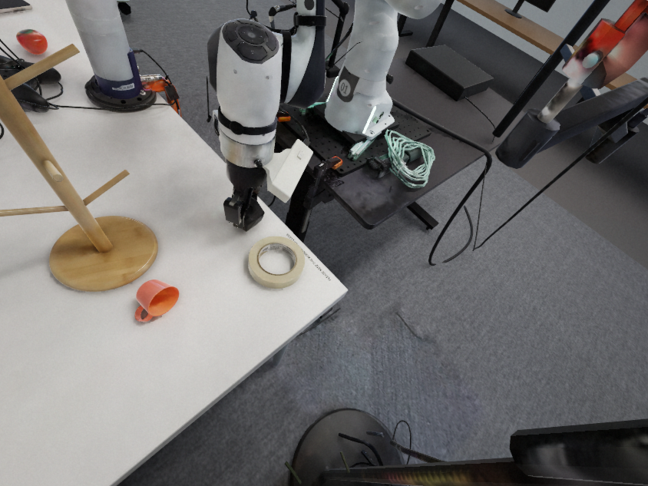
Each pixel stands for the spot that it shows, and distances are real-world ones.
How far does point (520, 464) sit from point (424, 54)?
4.770 feet

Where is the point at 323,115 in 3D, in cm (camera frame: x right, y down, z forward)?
(0.2, -35.6, 83.0)

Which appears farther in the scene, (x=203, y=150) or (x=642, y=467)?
(x=203, y=150)

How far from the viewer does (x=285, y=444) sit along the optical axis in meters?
1.034

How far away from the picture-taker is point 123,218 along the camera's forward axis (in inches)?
23.43

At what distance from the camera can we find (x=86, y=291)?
509 mm

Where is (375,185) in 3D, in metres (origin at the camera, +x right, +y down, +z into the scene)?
(0.141, -0.153, 0.775)

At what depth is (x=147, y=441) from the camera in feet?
1.339

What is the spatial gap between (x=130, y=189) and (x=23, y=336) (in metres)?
0.332

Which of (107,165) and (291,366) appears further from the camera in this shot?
(291,366)

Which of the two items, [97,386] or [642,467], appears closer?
[642,467]

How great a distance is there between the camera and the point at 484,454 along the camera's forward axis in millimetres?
1143

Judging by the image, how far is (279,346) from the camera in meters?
0.524

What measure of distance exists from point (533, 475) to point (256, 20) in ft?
1.979

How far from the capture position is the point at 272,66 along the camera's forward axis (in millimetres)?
380

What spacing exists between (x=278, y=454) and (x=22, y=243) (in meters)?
0.972

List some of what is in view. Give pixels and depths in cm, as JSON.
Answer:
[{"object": "red tomato", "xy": [34, 39], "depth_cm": 82.5}, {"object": "orange-red cup", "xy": [162, 294], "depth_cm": 53.2}, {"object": "flat black box", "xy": [456, 69], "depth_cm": 126.0}]

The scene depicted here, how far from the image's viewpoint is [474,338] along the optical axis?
57.48 inches
